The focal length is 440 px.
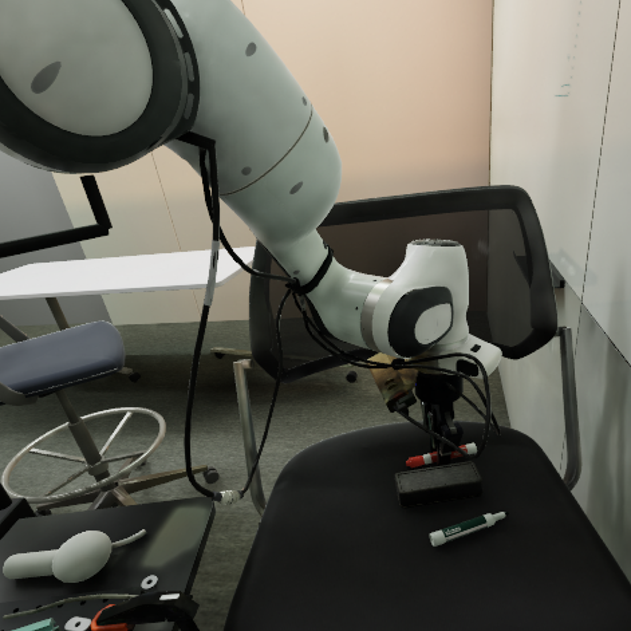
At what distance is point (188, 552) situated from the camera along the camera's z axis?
0.53m

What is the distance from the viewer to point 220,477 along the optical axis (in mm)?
1934

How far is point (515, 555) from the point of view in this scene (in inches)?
19.84

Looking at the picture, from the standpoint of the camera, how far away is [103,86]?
0.24 meters

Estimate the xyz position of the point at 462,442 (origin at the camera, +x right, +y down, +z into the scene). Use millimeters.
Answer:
(267, 232, 742)

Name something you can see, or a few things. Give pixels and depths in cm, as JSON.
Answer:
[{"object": "white ball handle", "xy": [63, 563], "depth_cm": 49.7}, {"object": "dark grey eraser", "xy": [410, 496], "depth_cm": 60.7}, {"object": "black chair", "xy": [318, 626], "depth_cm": 46.7}]

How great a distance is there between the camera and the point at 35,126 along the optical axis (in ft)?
0.79

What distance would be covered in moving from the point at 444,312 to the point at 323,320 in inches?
6.37

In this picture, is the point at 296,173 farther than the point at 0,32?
Yes

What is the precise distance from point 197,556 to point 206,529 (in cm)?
4.4

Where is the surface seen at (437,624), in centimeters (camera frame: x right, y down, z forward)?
(14.0, 35.5, 44.6)

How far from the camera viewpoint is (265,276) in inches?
18.08

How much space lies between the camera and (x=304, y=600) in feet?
1.63

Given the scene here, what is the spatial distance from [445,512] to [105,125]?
0.59 m

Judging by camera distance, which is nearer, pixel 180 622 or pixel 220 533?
pixel 180 622

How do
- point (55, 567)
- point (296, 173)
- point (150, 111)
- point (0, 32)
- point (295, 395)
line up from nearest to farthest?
point (0, 32) → point (150, 111) → point (296, 173) → point (55, 567) → point (295, 395)

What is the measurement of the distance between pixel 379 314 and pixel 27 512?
59.1 centimetres

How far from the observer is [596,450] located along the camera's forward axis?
0.75 m
